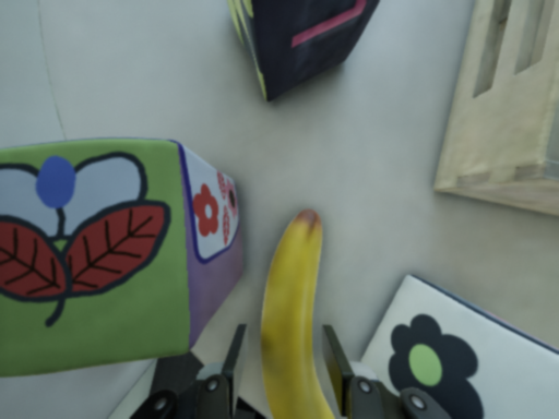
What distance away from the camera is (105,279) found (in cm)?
5.3

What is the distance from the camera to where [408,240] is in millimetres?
134

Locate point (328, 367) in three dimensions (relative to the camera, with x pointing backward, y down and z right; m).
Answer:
(-0.103, 0.099, 0.031)

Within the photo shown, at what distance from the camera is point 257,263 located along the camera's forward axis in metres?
0.13

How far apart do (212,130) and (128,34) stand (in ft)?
0.34

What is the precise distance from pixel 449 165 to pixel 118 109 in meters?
0.26

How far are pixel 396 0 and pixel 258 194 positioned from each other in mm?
193

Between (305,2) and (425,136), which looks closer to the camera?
(305,2)

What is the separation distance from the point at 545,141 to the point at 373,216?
8.5 cm

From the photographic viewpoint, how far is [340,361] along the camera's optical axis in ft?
0.28

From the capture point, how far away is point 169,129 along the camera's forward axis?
0.436ft

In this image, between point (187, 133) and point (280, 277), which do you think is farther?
point (187, 133)

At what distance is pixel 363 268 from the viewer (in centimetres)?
13.5

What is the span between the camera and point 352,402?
0.07 metres

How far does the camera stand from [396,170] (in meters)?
0.13

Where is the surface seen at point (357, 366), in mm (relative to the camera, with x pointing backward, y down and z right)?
(-87, 84, 42)

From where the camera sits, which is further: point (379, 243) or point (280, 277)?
point (379, 243)

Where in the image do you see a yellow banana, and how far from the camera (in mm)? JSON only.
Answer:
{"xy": [287, 271], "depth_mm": 100}
